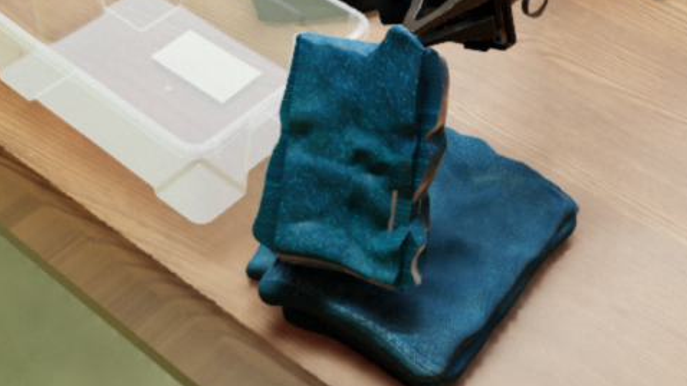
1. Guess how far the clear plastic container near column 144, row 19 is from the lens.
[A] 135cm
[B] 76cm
A
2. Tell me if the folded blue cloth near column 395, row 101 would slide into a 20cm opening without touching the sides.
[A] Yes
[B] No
A
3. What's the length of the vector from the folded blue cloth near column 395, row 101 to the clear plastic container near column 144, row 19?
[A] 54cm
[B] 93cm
A
